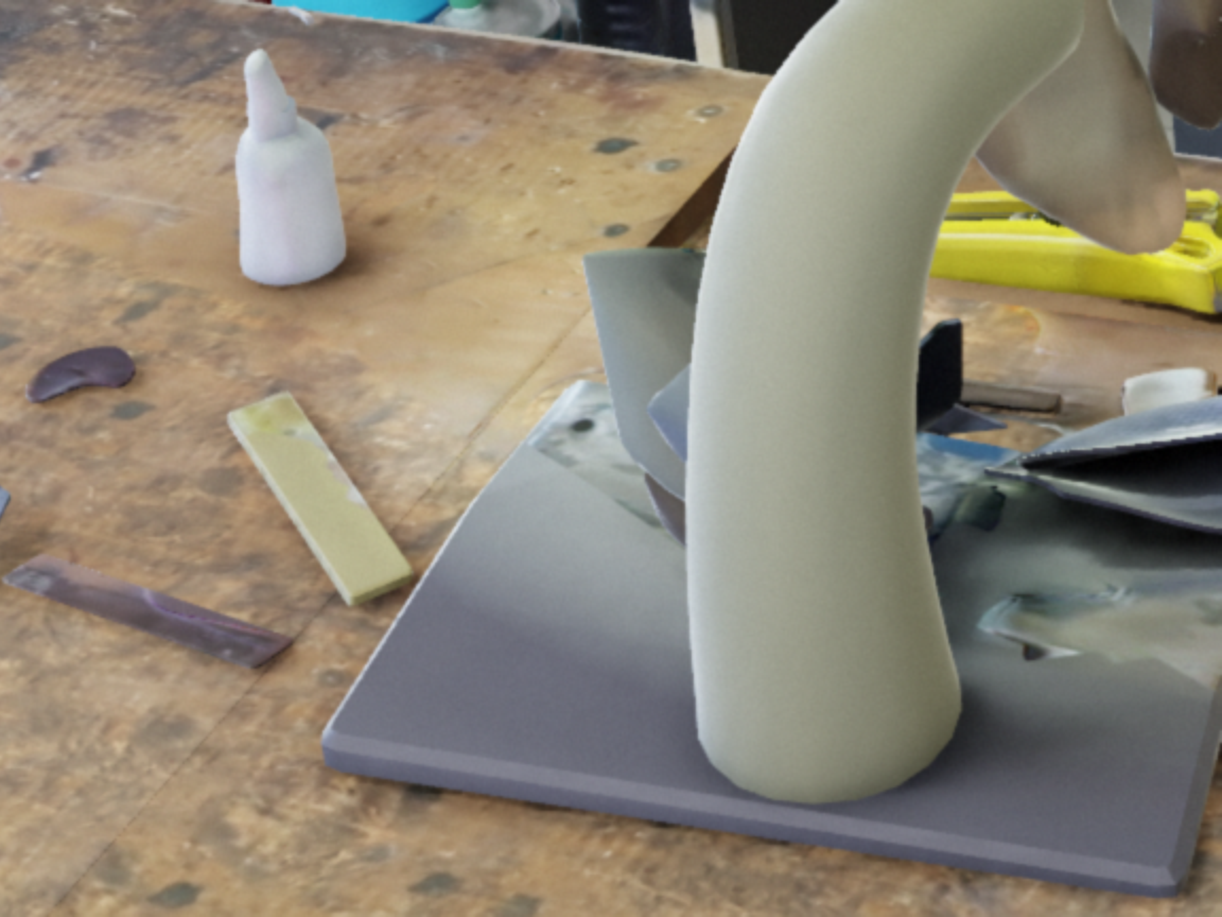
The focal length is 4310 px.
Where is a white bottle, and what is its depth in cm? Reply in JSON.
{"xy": [272, 228], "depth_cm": 125.5}
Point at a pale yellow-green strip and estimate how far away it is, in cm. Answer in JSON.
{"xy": [289, 436], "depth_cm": 119.5}
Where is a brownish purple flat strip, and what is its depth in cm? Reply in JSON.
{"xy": [58, 578], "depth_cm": 115.8}
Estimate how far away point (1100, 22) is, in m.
1.007
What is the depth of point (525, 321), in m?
1.232
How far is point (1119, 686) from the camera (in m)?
1.029
